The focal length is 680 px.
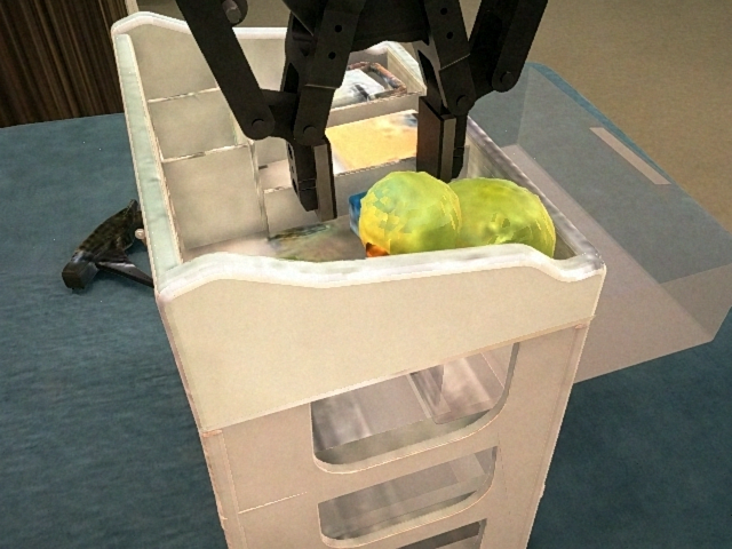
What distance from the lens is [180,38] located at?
0.343m

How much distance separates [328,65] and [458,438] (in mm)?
157

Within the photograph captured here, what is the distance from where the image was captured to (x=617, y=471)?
419 mm

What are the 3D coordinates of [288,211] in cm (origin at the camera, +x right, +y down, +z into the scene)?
(-3.4, -2.8, 29.7)

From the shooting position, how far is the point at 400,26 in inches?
9.12

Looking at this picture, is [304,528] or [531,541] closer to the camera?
[304,528]

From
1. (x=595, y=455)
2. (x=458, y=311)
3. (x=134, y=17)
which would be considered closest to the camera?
(x=458, y=311)

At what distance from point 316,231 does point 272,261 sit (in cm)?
10.4

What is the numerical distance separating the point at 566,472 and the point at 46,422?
1.129 feet

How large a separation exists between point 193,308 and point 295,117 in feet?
0.278

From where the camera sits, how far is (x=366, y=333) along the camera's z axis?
21.9 cm

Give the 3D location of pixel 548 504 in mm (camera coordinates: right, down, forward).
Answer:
(109, 138, 403)

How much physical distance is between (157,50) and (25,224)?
36.2cm

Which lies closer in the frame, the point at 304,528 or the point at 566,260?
the point at 566,260

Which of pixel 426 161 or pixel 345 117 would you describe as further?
pixel 345 117

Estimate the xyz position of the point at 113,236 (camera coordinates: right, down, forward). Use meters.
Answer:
(-0.215, -0.033, 0.576)

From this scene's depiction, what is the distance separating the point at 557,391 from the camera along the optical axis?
0.279 m

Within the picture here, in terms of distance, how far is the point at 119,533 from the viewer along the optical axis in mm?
396

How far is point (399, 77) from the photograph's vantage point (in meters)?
0.376

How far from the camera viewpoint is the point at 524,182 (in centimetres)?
27.6

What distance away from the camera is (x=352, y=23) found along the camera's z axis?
0.219 m

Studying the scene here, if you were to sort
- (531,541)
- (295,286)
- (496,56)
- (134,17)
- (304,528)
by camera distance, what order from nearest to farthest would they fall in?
(295,286) → (496,56) → (304,528) → (134,17) → (531,541)

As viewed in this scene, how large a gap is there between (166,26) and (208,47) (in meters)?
0.143
